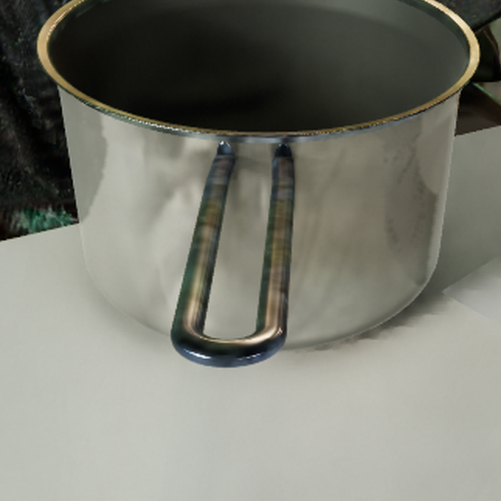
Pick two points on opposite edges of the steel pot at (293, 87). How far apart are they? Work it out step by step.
True size ~ 15.0 cm
Edges: (76, 198), (457, 108)
Size in pixels = sqrt((457 - 76)**2 + (198 - 108)**2) = 391 px
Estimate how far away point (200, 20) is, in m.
0.50
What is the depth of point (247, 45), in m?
0.52
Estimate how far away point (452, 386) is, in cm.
42.0
